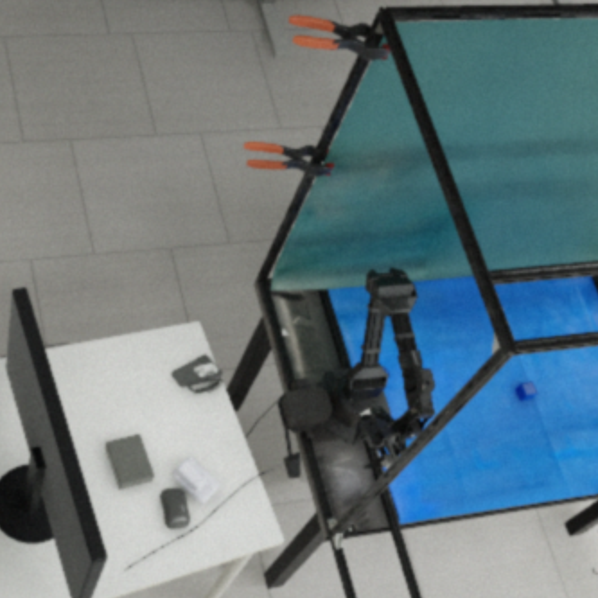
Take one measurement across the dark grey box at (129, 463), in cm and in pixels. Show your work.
Physical size ≈ 12.4 cm
Edge pixels: (121, 438), (137, 484)
Apparent size = √((137 − 121)² + (484 − 438)²) = 49 px
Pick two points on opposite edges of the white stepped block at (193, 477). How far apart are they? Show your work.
Physical size ≈ 11.5 cm
Edge pixels: (179, 463), (211, 495)
Apparent size = √((211 − 179)² + (495 − 463)²) = 45 px
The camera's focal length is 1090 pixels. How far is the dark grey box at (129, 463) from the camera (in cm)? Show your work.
Distance = focal length × physical size / apparent size = 1090 × 12.4 / 49 = 275.8 cm
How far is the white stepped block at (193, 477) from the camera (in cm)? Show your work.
Distance = focal length × physical size / apparent size = 1090 × 11.5 / 45 = 278.6 cm
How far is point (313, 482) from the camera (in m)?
2.80
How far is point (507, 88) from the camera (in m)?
2.44
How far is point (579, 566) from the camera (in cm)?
367.4
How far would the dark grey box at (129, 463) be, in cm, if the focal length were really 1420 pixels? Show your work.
Distance = focal length × physical size / apparent size = 1420 × 12.4 / 49 = 359.3 cm
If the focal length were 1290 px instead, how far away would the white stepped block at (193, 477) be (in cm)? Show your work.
Distance = focal length × physical size / apparent size = 1290 × 11.5 / 45 = 329.7 cm
